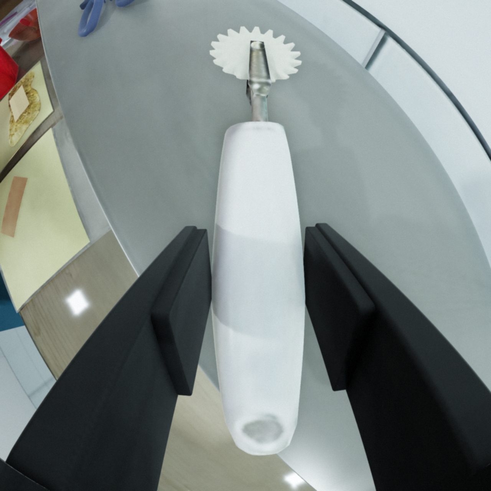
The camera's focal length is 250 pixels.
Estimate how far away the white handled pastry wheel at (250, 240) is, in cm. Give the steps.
Physical span ≈ 2.7 cm
Endpoints: (213, 241), (301, 240)
Span in pixels = √((301 − 213)² + (241 − 240)²) = 88 px
Depth = focal length × physical span / span in pixels = 250 × 2.7 / 88 = 7.7 cm
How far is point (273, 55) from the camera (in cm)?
8.6
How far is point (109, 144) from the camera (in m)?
0.12
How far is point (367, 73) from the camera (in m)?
0.12
